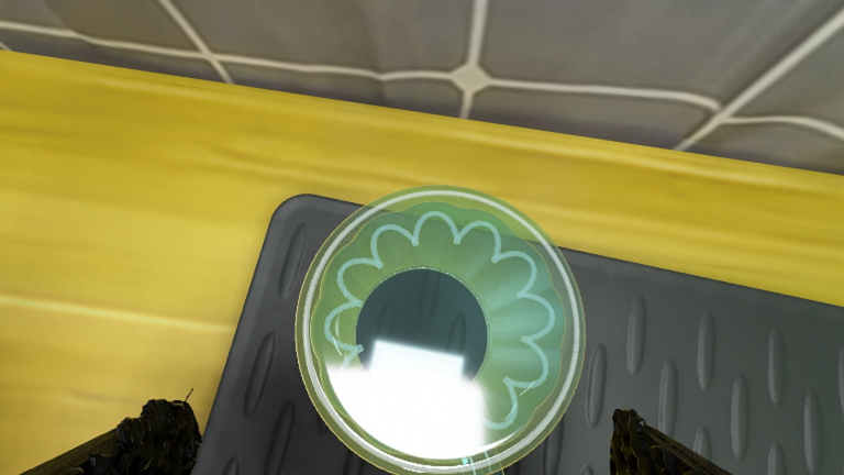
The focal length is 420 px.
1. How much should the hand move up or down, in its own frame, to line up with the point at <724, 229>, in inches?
down: 0.5 in
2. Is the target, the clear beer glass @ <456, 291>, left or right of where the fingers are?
right
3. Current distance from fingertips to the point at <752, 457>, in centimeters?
23.7 cm
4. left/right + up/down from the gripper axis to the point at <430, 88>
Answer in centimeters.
right: 1.0 cm, up: 6.9 cm
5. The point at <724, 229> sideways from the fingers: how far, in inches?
right: 7.6 in
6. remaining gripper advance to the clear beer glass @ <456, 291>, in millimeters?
21 mm
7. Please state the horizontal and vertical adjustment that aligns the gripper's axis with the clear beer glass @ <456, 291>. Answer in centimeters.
right: 1.3 cm, up: 2.3 cm
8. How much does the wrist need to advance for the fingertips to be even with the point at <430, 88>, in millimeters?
199 mm
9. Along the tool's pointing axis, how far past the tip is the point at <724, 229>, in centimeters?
17.4 cm
